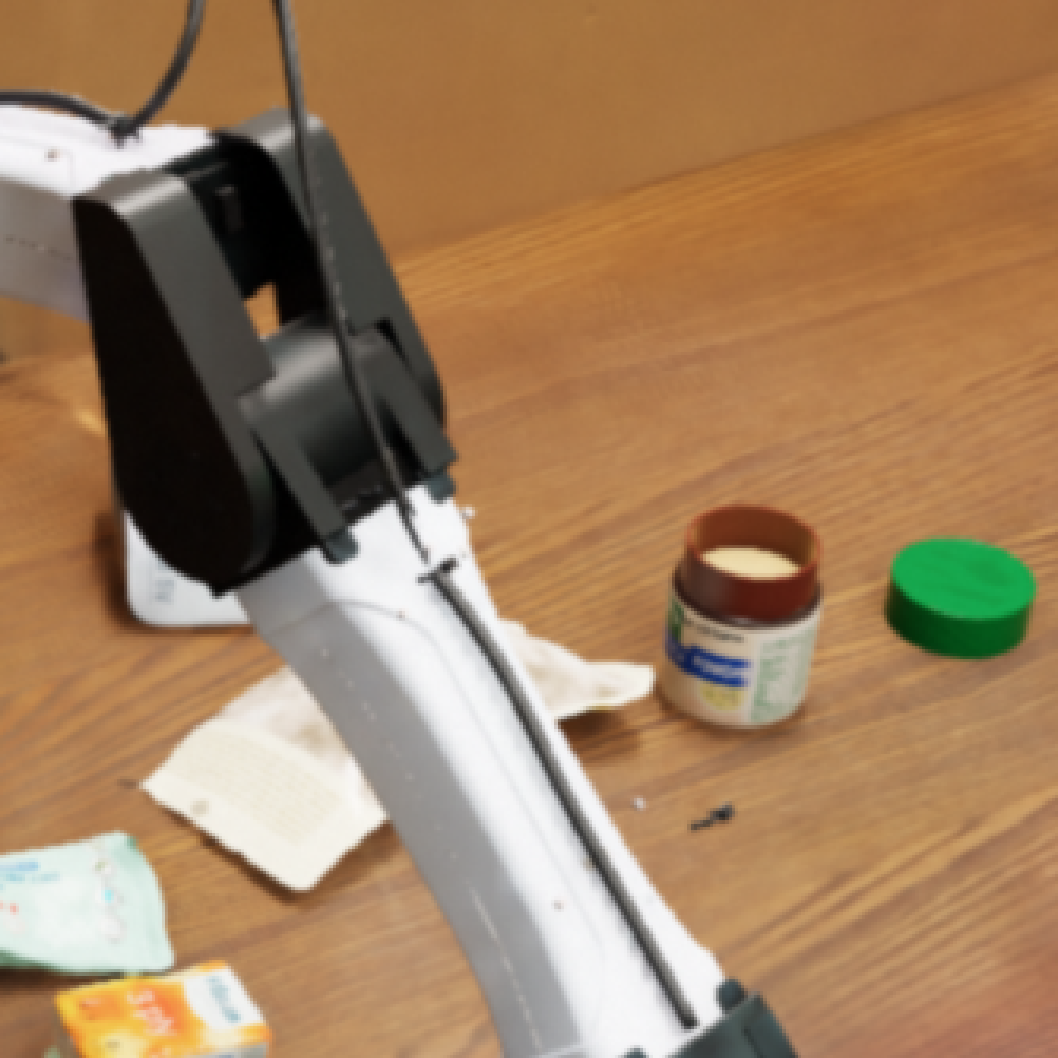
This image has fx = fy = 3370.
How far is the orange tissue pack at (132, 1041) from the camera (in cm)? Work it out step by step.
Real size ≈ 7.6 cm
Edges: (63, 1057), (259, 1014)
Apparent size = √((259 - 63)² + (1057 - 1014)²) = 201 px
Distance from the camera = focal length · real size / apparent size = 3370 · 7.6 / 201 = 127.4 cm
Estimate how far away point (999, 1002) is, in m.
1.373
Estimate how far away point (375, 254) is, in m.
1.063
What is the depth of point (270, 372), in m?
1.032
